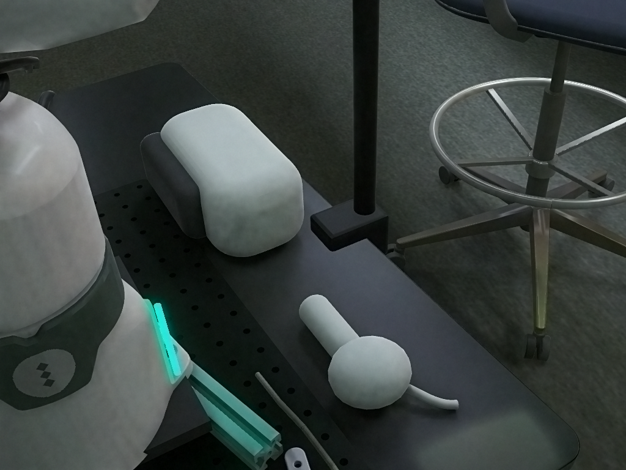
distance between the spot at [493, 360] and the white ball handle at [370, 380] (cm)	12.1
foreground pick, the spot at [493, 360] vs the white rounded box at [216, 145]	spot at [493, 360]
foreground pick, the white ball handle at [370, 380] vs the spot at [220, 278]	white ball handle at [370, 380]
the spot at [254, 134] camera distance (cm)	71.4
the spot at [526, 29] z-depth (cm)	133.4
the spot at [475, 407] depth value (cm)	56.1
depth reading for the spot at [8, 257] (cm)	36.4
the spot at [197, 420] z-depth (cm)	50.8
